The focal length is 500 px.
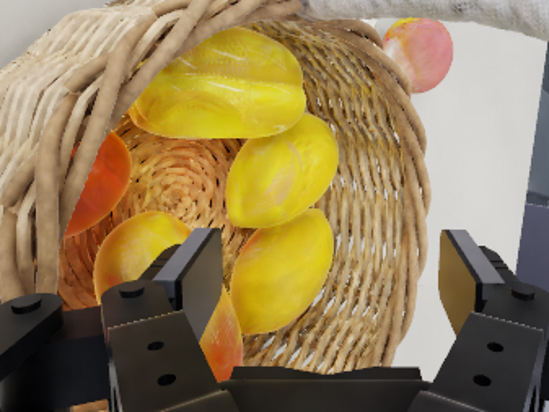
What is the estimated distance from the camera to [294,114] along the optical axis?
0.793 ft

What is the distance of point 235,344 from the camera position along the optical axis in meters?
0.252

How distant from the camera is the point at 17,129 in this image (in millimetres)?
159

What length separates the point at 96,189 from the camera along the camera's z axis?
0.640ft

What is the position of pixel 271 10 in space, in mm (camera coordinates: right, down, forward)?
(0, -71, 170)

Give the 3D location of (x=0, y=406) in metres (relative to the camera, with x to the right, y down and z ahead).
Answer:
(-0.051, 0.036, 0.112)

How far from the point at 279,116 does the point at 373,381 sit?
0.168 metres

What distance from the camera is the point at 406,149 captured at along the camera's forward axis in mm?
245

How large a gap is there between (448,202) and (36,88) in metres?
0.427

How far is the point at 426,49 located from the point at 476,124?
22.1 cm

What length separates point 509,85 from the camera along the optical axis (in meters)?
0.565

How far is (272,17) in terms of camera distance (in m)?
0.173

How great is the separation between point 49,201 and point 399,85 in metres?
0.164

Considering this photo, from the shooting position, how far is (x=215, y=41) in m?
0.207

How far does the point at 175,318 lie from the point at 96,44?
11.0cm

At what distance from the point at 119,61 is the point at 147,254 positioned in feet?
0.300

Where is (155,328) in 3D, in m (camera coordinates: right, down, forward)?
(-0.018, 0.019, 0.090)

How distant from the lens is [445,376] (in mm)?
73
